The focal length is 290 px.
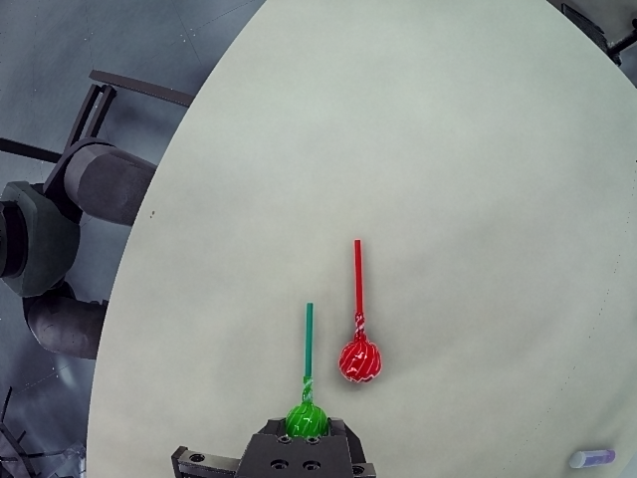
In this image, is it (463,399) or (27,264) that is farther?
(27,264)

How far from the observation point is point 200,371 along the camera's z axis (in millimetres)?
187

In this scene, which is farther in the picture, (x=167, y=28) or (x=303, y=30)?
(x=167, y=28)

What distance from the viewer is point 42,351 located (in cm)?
100.8

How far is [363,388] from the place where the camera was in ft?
0.606

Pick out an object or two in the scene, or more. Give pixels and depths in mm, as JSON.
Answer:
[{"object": "red lollipop", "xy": [367, 363], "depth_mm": 159}, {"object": "green lollipop", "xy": [305, 413], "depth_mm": 146}]

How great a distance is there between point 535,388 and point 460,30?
310 mm

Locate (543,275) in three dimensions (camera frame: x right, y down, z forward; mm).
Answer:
(176, 28, 179)

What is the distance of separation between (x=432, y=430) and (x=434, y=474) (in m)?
0.059

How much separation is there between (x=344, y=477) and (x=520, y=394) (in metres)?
0.210

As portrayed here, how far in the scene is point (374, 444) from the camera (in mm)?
186

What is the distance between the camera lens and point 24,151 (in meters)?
0.566

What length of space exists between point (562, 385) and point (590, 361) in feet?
0.139

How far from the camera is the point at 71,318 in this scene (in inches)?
11.74

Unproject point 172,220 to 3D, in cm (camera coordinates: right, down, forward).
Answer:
(-10.1, -1.3, 18.5)

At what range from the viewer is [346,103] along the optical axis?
179 millimetres

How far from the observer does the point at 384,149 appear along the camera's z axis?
18.0cm

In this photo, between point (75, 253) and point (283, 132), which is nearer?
point (283, 132)
